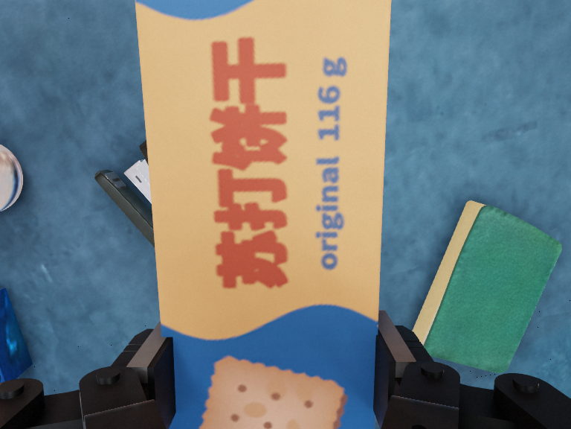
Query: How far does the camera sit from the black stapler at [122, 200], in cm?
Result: 34.7cm.
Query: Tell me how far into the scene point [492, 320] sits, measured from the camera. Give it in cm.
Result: Around 36.2cm.
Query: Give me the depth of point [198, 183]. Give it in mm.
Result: About 124mm from the camera.
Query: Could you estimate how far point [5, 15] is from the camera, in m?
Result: About 0.355m.
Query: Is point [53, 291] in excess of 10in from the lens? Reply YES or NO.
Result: YES
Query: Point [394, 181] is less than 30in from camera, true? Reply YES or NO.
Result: YES
